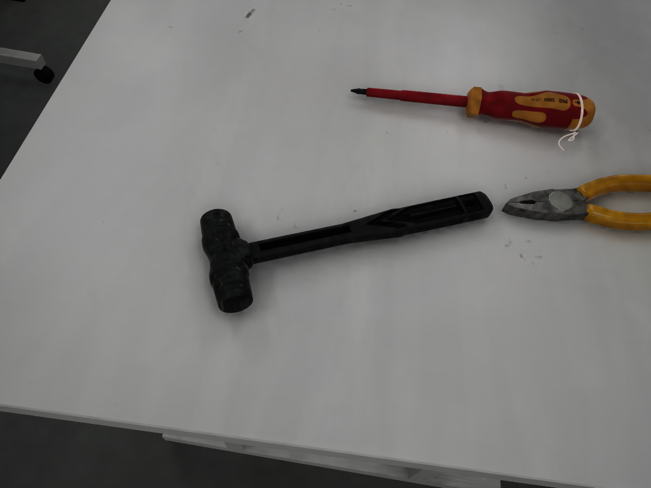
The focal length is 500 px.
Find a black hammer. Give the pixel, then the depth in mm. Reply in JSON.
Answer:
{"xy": [402, 222], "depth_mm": 351}

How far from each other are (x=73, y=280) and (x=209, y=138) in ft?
0.497

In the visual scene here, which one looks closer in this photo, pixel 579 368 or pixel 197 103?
pixel 579 368

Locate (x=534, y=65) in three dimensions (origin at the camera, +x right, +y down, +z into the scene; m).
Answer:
(0.202, -0.173, 0.481)

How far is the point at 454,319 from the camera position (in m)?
0.331

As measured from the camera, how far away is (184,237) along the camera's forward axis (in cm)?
35.3

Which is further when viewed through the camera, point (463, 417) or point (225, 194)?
point (225, 194)

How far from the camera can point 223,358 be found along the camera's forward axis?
0.308 meters

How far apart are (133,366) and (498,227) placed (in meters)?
0.270

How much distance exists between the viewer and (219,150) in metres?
0.399

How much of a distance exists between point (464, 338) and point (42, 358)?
26.2 centimetres

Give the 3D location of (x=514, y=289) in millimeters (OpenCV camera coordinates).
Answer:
(131, 32, 346)

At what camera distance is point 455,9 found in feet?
1.718

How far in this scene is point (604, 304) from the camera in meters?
0.344

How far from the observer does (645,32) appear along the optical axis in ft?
1.713

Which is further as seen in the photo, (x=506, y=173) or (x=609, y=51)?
(x=609, y=51)

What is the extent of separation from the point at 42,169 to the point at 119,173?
0.057m

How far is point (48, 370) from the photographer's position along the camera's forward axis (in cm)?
29.7
